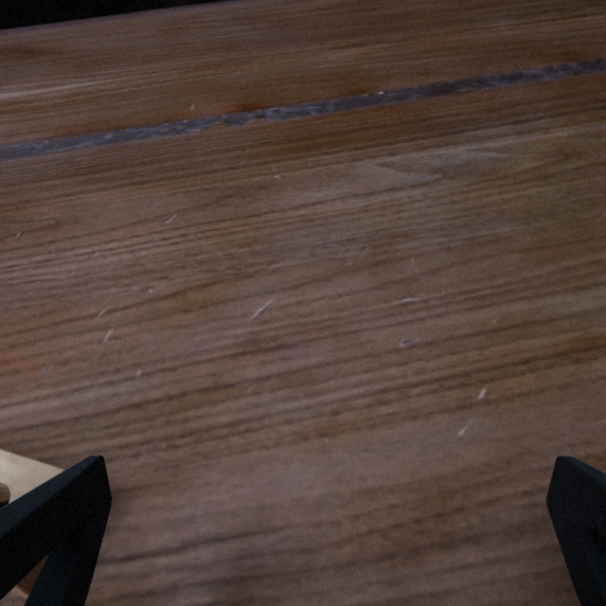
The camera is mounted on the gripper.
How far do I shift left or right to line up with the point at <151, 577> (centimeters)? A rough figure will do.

left by 5 centimeters

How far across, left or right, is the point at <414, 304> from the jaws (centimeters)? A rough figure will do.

right by 4 centimeters

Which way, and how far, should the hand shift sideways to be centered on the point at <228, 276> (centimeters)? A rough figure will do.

left by 4 centimeters

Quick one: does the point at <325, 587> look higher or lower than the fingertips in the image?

lower

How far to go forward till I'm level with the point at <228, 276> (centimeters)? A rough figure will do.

14 centimeters

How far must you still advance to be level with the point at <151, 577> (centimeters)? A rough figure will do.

2 centimeters

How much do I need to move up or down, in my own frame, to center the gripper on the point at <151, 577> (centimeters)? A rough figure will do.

down by 6 centimeters

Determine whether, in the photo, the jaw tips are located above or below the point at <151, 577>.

above

